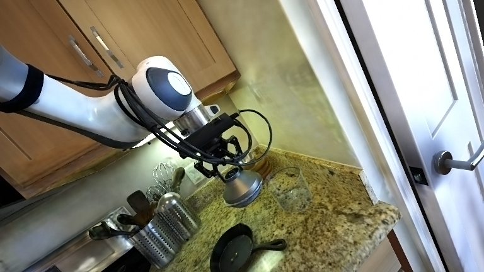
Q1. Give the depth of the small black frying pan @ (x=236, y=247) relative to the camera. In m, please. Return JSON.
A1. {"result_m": 0.476}

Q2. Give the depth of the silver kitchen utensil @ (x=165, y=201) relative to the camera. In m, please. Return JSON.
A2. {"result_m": 0.558}

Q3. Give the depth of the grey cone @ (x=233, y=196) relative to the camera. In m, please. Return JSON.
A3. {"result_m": 0.402}

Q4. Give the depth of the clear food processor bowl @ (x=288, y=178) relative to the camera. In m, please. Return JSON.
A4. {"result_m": 0.566}

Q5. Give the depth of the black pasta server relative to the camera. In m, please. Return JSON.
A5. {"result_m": 0.543}

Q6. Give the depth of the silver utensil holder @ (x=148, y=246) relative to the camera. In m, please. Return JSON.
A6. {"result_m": 0.574}

